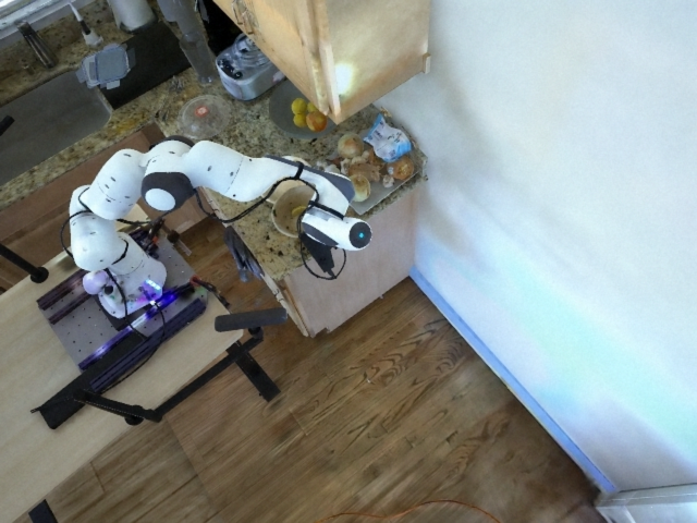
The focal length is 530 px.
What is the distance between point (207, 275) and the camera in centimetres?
281.5

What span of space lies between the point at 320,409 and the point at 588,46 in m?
1.93

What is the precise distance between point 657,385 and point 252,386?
172.6 centimetres

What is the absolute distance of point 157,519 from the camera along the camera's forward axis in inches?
91.33

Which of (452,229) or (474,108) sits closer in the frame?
(474,108)

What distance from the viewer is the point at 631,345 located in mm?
1440

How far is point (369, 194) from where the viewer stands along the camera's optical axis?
1868mm

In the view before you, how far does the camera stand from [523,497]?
2.24 m

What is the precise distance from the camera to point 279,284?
6.567ft

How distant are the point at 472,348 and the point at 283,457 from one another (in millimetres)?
1014

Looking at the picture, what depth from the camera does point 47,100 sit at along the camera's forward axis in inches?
92.11

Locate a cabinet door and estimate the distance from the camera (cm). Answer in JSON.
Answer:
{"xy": [273, 28], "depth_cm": 134.6}

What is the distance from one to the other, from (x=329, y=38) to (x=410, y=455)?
5.986 feet

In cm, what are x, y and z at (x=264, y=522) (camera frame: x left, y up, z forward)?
(36.5, -112.7, 227.9)

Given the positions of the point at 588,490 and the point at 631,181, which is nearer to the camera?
the point at 631,181

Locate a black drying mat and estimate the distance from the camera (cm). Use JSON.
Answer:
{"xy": [158, 67], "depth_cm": 220.8}

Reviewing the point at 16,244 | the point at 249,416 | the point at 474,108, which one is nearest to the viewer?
the point at 474,108

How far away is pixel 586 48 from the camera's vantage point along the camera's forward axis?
98.1 centimetres

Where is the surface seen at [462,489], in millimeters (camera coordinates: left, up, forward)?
(-490, -983, 2271)

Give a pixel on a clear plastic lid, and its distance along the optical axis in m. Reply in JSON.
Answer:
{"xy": [207, 119], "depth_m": 2.035}
